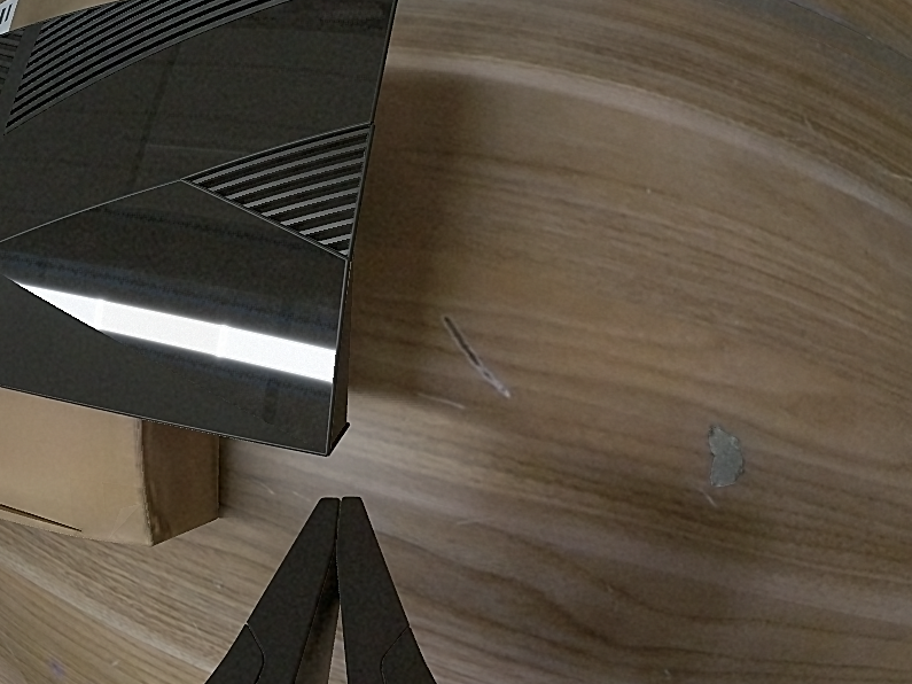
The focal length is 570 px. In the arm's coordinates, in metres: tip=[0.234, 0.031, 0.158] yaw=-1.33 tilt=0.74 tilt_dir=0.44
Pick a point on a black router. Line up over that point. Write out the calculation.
Black router: at (195, 259)
Where the gripper would land: (411, 460)
Gap right in the image ~ -0.040 m
Gap up in the image ~ 0.058 m
Image right, in the arm's axes = (cos(yaw), sin(yaw)) = (cos(-1.33), sin(-1.33)) = (0.238, -0.971)
Image up, in the arm's axes = (-sin(yaw), cos(yaw)) = (0.971, 0.238)
Move = gap right * image right + gap up * image up = -0.040 * (0.238, -0.971) + 0.058 * (0.971, 0.238) = (0.047, 0.053) m
Goal = tip + move = (0.234, 0.031) + (0.047, 0.053) = (0.281, 0.084) m
Distance to move = sqrt(0.047**2 + 0.053**2) = 0.071 m
Lined up before moving (within 0.02 m)? 0.071 >= 0.02, so no
